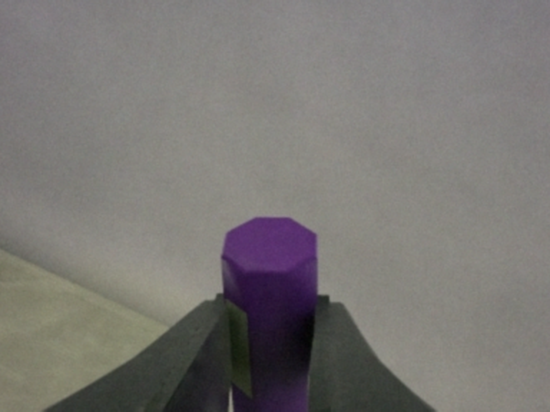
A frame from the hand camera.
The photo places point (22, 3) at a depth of 56 centimetres.
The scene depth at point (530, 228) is 42 centimetres.
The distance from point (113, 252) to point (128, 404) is 58 centimetres.
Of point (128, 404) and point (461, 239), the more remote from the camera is point (461, 239).
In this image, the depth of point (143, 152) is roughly 57 centimetres.
